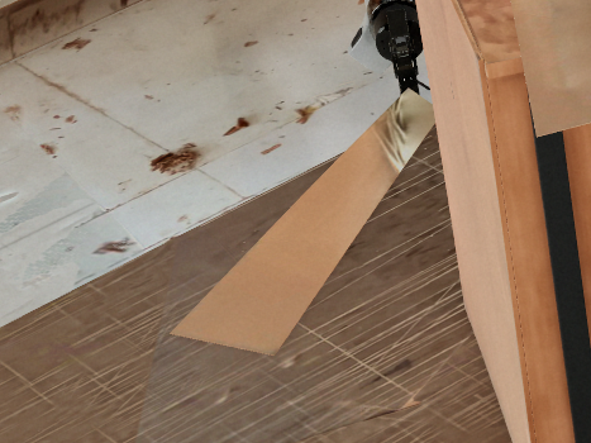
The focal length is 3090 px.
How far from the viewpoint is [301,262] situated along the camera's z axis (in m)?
4.08

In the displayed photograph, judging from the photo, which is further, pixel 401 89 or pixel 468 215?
pixel 401 89

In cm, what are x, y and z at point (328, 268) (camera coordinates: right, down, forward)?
(4.3, 6.2, 405.1)

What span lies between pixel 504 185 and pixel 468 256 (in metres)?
0.47

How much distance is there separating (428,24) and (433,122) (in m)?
0.74

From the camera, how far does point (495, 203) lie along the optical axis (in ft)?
10.82

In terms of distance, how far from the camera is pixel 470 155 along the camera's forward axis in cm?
345.1

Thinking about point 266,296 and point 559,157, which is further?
point 266,296

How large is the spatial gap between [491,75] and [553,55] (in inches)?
2.66

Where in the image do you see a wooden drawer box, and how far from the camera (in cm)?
[568, 219], 327.5 cm

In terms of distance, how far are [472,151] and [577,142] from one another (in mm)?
200

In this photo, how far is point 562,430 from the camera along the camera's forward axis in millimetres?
3419

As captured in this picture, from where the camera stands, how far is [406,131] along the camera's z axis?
4.33 metres

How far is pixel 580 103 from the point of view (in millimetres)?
3065

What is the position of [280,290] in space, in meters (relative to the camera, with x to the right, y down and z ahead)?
(-0.020, 0.090, 4.025)

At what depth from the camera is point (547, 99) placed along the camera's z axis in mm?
3083

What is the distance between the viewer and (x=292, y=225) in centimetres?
416.1

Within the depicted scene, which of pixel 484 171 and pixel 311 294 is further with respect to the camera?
pixel 311 294
